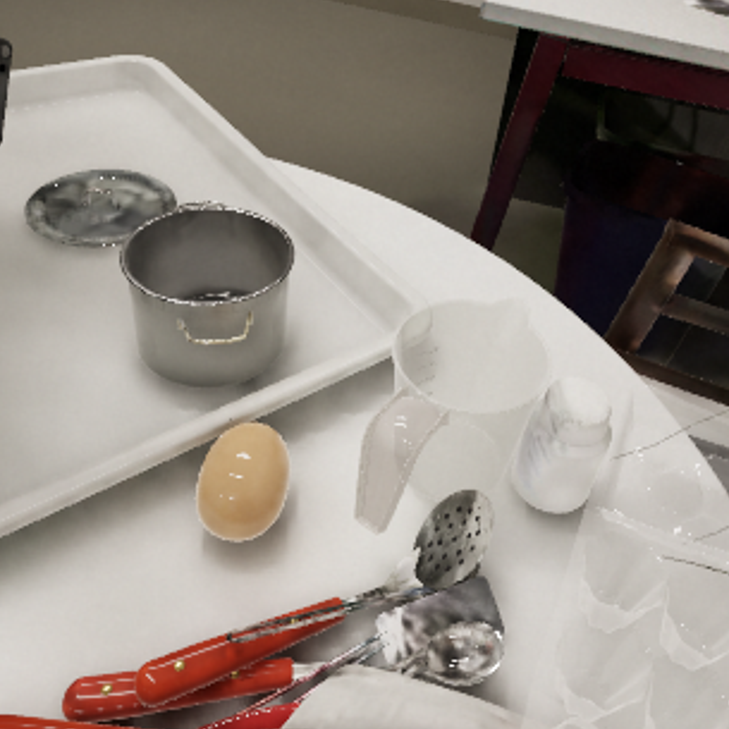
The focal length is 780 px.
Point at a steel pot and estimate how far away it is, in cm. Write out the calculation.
Position in the image: (228, 273)
Edges: (206, 200), (206, 386)
Size in the image = 386 − 200 = 186 px
Actual size ≈ 11.6 cm
Depth = focal length × actual size ÷ size in the image = 780 × 11.6 ÷ 186 = 48.6 cm
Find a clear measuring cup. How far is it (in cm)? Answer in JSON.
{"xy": [481, 421], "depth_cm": 37.5}
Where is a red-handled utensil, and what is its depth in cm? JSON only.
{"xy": [99, 696], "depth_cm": 31.2}
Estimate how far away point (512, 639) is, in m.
0.373
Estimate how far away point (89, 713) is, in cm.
30.9
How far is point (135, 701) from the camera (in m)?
0.314
